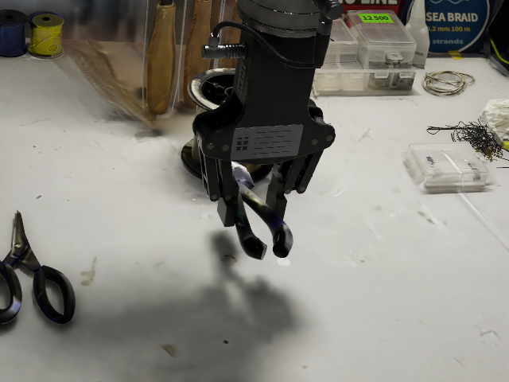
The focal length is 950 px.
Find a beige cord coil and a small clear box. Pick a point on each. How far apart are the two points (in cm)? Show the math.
Beige cord coil: pixel (431, 76), depth ≈ 92.9 cm
Small clear box: pixel (446, 171), depth ≈ 77.9 cm
Difference in the image plane ≈ 9.8 cm
Depth difference = 92.9 - 77.9 = 15.0 cm
Straight-line distance = √(difference in the image plane² + depth difference²) = √(9.8² + 15.0²) = 17.9 cm
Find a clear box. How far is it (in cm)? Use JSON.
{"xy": [387, 41], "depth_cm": 88.8}
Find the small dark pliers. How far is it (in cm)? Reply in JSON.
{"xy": [279, 225], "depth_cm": 62.2}
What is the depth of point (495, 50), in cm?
97.4
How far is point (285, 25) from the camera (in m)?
0.533
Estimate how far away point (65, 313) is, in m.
0.603
